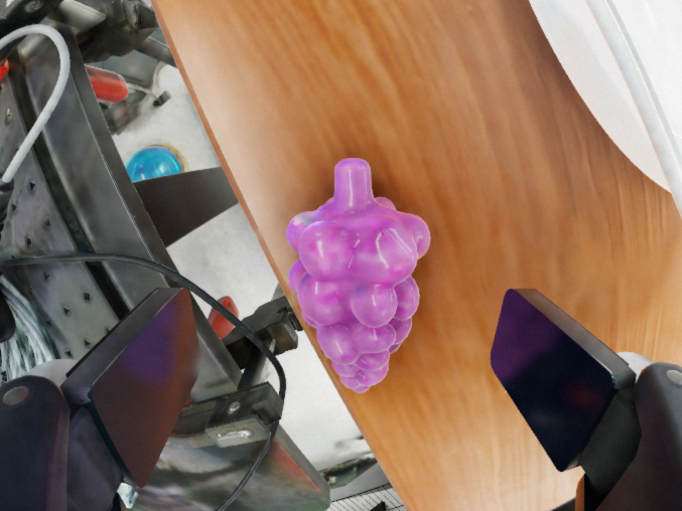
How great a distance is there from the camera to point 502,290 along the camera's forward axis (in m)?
0.13

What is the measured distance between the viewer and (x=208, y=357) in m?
0.18

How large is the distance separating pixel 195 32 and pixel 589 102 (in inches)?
5.25

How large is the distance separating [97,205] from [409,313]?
0.565 ft

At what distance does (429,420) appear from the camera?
146 mm

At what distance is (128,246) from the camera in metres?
0.16

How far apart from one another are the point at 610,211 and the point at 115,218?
0.25 m

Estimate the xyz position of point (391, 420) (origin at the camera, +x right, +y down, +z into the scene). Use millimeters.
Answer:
(25, 78, 145)

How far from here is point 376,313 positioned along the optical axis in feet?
0.27

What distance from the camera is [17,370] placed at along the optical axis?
0.15 m

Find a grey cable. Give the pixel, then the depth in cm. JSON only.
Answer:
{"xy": [48, 109], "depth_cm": 10.5}

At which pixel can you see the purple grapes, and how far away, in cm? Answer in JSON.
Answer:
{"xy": [356, 246], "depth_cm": 8.0}

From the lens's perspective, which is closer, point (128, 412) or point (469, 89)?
point (128, 412)

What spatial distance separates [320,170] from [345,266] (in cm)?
4.4

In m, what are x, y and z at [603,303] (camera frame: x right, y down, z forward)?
(0.132, 0.022, 0.131)

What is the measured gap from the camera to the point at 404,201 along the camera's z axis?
116mm

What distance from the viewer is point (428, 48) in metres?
0.10

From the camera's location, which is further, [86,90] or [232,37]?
[86,90]

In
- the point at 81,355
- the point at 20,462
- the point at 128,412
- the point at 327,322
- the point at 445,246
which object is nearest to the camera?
the point at 20,462
